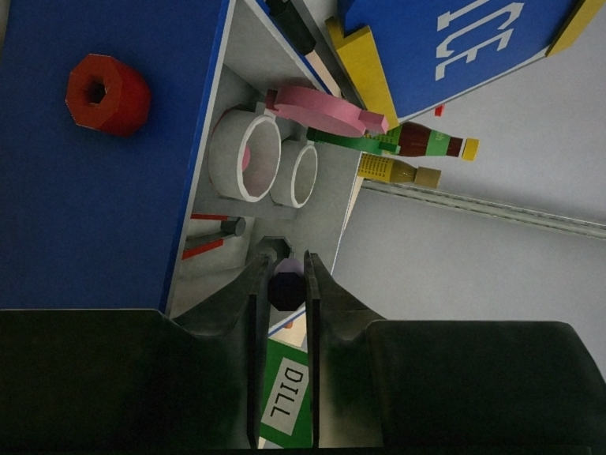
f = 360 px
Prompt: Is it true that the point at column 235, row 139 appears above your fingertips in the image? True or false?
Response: True

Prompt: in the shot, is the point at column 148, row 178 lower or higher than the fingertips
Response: Higher

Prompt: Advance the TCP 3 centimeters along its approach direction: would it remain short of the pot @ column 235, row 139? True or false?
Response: True

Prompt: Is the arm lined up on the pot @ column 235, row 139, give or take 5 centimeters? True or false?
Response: True

